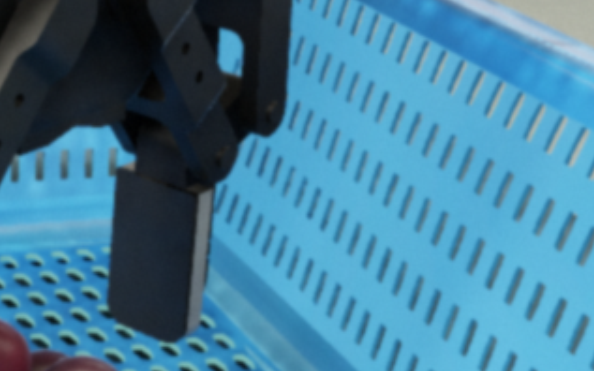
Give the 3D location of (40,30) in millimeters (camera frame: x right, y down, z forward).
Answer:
(-45, -27, 293)

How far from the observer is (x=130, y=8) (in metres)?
0.32

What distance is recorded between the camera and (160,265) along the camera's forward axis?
376 millimetres

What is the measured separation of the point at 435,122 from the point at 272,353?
79 millimetres

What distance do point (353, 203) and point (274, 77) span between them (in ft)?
0.17

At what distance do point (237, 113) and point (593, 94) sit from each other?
0.08 metres

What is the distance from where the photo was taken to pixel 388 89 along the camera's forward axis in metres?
0.41

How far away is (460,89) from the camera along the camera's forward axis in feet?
1.26

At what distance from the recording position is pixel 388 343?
394 millimetres

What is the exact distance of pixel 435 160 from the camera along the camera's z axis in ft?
1.27

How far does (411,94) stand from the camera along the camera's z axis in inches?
15.76

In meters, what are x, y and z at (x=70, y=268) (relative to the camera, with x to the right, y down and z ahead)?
(-0.063, 0.023, 0.464)

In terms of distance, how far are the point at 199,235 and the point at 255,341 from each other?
0.07 m

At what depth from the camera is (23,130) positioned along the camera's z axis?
0.984ft

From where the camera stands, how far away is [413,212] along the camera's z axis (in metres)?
0.39

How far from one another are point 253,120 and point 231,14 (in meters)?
0.03

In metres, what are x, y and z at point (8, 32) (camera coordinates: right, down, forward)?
(-0.051, -0.027, 0.295)

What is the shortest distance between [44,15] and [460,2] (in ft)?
0.44
